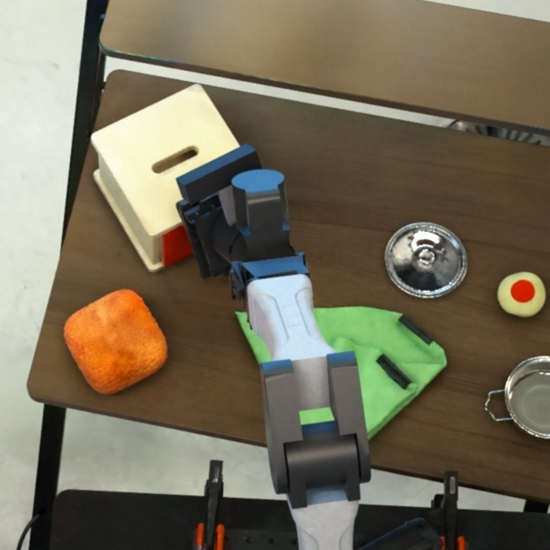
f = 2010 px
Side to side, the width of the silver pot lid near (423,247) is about 0.10 m.
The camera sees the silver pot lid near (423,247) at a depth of 2.40 m.
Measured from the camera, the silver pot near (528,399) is 2.31 m away.
